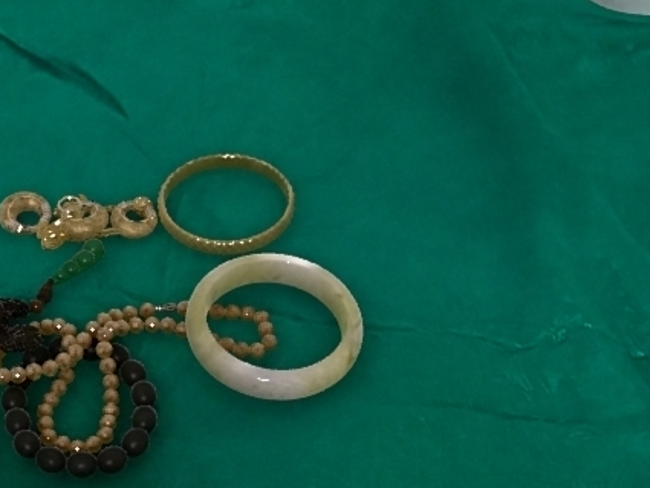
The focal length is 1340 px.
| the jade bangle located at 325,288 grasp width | 7.8 cm |
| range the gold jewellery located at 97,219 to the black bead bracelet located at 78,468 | 15.1 cm |
